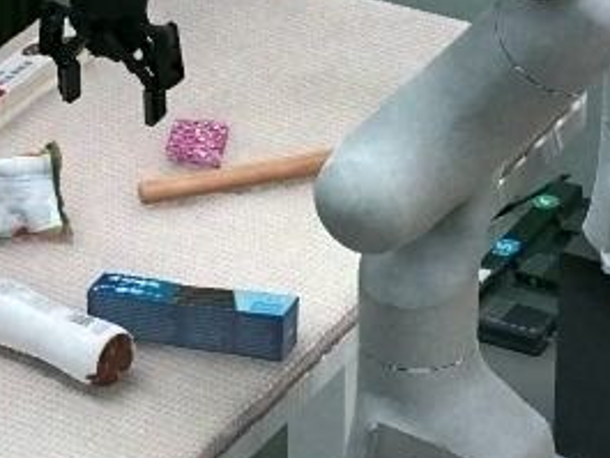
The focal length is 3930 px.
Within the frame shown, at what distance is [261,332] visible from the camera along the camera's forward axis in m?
3.844

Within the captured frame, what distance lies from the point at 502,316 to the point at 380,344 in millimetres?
1708

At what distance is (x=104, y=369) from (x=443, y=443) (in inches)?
15.13

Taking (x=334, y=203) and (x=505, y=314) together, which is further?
(x=505, y=314)

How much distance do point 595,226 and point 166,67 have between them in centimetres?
60.7

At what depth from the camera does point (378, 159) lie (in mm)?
3418

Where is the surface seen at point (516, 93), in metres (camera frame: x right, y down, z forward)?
(0.182, -0.116, 3.368)

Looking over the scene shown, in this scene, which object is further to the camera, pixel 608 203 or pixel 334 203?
pixel 608 203

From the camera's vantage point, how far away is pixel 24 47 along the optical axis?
14.287 ft

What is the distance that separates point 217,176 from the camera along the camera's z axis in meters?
4.137

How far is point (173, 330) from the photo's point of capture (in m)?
3.869

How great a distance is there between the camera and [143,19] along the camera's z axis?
3.626m

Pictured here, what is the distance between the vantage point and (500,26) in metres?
3.358

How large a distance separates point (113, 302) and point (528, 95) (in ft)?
2.177

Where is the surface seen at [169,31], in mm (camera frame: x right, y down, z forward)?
(-125, -182, 3612)

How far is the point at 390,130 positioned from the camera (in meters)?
3.428
